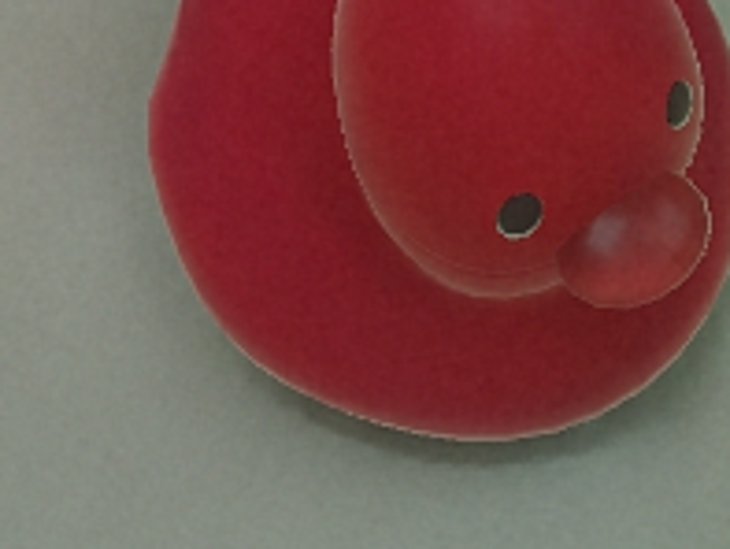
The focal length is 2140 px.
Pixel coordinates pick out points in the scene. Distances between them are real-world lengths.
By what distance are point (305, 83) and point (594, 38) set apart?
1.31 inches

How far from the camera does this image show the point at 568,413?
17.1cm

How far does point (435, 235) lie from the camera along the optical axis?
0.493 feet

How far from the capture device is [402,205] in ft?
0.493

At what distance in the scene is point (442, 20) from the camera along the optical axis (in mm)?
141

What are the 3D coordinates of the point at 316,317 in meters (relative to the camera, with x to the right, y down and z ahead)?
(-0.004, 0.003, 0.167)

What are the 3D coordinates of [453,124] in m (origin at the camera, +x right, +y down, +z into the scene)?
(0.006, -0.010, 0.143)

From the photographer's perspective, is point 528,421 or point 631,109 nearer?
point 631,109

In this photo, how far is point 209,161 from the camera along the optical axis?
6.73 inches

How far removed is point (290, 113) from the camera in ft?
0.553

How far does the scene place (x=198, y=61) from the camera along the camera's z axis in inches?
6.89

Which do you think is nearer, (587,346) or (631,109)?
(631,109)

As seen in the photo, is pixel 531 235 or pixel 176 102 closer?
pixel 531 235

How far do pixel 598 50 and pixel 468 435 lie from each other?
1.68 inches

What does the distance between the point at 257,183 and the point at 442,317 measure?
0.018m

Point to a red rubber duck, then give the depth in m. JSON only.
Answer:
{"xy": [357, 94], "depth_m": 0.148}

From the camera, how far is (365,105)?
14.8 cm

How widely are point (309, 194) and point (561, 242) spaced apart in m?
0.024
